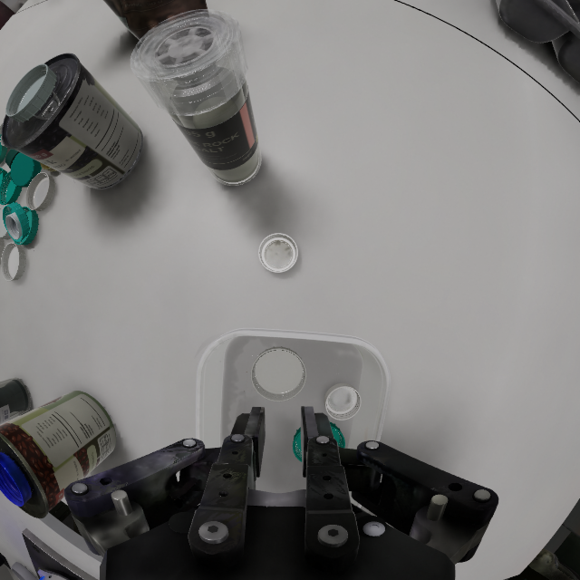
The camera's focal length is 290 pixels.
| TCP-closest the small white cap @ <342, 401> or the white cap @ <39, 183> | small white cap |
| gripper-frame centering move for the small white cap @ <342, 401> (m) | 0.044 to the right / 0.013 down |
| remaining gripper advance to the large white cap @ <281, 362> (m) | 0.062 |
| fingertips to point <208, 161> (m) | 0.161 |
